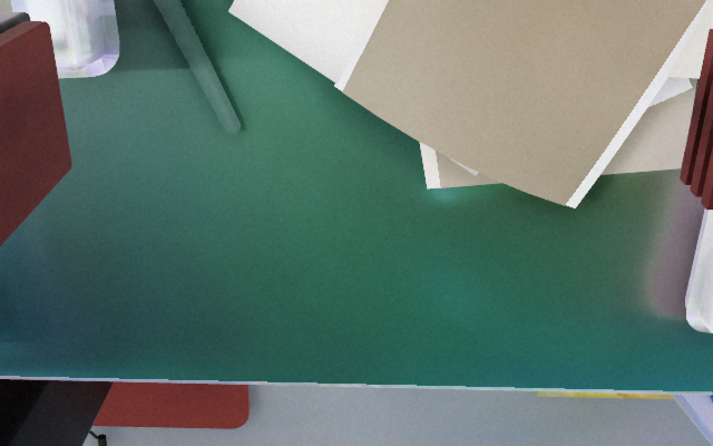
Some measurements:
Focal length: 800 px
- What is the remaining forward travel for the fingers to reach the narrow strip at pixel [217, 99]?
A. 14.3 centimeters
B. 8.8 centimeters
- A
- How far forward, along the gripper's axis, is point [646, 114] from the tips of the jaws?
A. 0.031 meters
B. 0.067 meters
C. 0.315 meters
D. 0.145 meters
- D
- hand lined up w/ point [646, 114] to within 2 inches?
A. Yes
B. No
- B
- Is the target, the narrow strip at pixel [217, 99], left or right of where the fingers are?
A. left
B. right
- A
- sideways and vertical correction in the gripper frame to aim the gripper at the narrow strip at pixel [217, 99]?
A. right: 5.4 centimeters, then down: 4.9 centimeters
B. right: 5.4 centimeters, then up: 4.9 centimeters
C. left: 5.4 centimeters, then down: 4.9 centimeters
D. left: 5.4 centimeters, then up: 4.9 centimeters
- C
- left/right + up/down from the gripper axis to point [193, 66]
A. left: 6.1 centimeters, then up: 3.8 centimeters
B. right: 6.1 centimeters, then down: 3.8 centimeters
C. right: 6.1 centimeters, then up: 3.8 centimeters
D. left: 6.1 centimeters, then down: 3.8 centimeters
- D
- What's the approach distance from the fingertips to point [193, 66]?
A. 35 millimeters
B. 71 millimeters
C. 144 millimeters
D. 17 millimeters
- C
